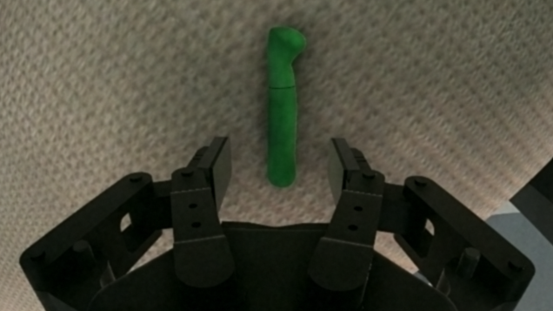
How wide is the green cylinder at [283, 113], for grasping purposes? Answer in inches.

0.5

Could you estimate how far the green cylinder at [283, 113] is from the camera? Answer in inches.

6.0

